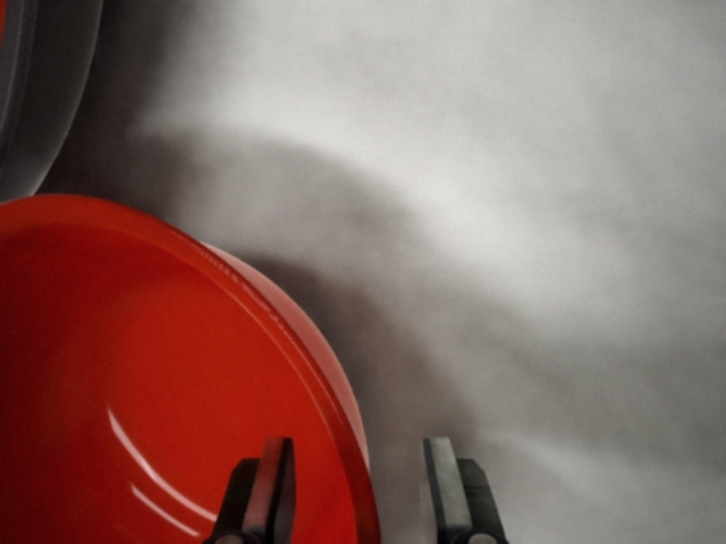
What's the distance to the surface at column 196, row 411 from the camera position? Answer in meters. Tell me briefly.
From the viewpoint of this photo, the surface at column 196, row 411 is 0.230 m away.
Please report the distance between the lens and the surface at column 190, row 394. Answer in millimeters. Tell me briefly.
The surface at column 190, row 394 appears at a camera distance of 229 mm.
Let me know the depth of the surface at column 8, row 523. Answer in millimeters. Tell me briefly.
The surface at column 8, row 523 appears at a camera distance of 222 mm.
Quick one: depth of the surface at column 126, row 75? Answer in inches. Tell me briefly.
The surface at column 126, row 75 lies at roughly 8.3 in from the camera.
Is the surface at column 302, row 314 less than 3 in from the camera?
no
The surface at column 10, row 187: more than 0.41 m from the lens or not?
no
